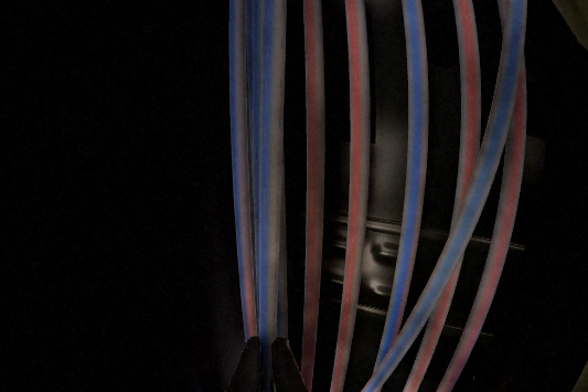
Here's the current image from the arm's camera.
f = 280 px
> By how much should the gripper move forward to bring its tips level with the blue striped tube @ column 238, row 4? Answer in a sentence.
The fingertips would draw even with the blue striped tube @ column 238, row 4 after a forward move of 0.04 m.
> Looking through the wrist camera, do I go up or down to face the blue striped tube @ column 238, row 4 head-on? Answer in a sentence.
In the wrist camera image, pointing straight at the blue striped tube @ column 238, row 4 requires the gripper to move up.
